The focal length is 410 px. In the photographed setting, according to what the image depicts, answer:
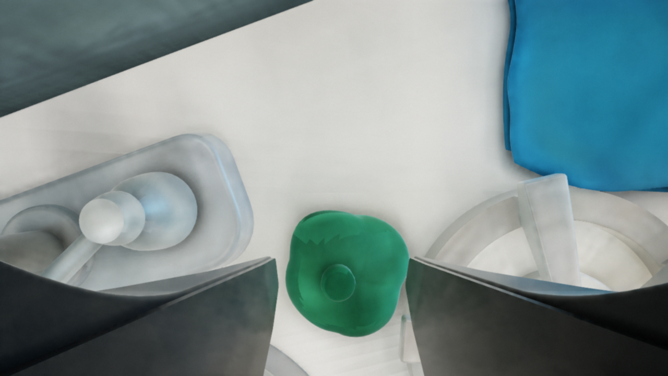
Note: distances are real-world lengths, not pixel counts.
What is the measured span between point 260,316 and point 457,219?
11.6 centimetres

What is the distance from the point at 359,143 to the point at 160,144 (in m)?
0.083

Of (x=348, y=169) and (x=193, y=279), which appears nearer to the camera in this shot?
(x=193, y=279)

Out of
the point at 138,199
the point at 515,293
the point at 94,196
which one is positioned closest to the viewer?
the point at 515,293

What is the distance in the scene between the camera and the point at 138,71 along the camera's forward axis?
0.181 metres

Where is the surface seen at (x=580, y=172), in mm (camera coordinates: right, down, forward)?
(101, -7, 169)

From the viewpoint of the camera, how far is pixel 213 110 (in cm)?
18.1

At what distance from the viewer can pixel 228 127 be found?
18.2 cm

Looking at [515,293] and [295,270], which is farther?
[295,270]

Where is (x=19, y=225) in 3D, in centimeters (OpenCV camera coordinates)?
(-12.5, 1.5, 16.4)

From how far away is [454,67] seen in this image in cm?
18.0

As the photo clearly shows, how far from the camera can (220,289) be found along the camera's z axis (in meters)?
0.062

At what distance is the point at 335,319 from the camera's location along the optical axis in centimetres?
15.4

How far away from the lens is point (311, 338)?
18.4cm

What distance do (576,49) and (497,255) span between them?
9.2cm

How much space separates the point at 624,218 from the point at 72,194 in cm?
22.8

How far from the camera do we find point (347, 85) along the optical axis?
0.181 metres

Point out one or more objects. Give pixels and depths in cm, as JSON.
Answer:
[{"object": "tap handle", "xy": [120, 219], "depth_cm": 12.2}, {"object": "green pepper", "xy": [369, 258], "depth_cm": 15.3}]
